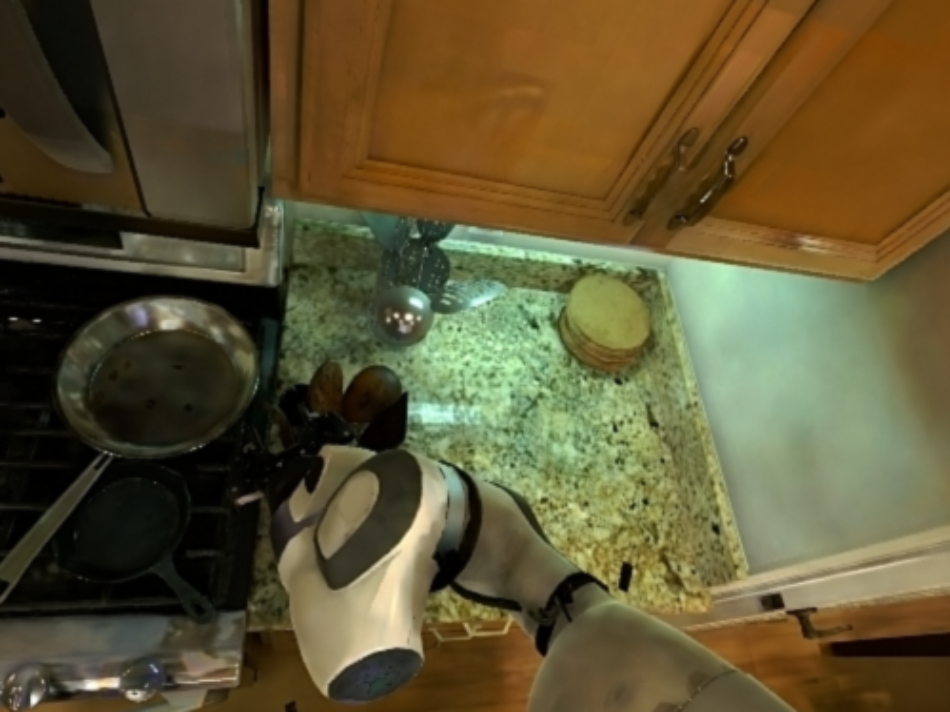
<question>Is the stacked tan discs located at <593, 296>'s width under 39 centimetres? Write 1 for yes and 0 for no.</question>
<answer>1</answer>
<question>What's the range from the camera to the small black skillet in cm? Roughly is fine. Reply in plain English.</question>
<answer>The small black skillet appears at a camera distance of 80 centimetres.</answer>
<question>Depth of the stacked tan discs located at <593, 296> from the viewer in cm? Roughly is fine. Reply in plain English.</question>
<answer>The distance from the camera to the stacked tan discs located at <593, 296> is 116 centimetres.</answer>
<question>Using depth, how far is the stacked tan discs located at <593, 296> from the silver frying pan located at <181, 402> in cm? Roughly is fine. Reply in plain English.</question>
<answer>As the crow flies, the stacked tan discs located at <593, 296> to the silver frying pan located at <181, 402> is 76 centimetres.</answer>
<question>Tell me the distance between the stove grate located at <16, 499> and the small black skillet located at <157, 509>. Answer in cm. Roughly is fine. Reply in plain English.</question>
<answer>The direct distance between the stove grate located at <16, 499> and the small black skillet located at <157, 509> works out to 18 centimetres.</answer>
